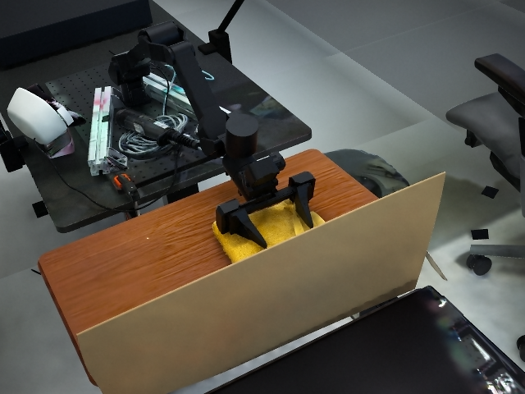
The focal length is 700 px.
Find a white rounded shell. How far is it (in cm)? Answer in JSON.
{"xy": [54, 118], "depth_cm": 150.4}
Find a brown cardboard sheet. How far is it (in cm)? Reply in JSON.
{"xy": [241, 291], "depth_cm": 102.2}
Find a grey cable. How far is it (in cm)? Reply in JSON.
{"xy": [129, 135], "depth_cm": 161.3}
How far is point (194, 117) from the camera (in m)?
1.66
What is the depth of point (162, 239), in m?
1.28
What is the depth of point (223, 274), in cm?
97.0
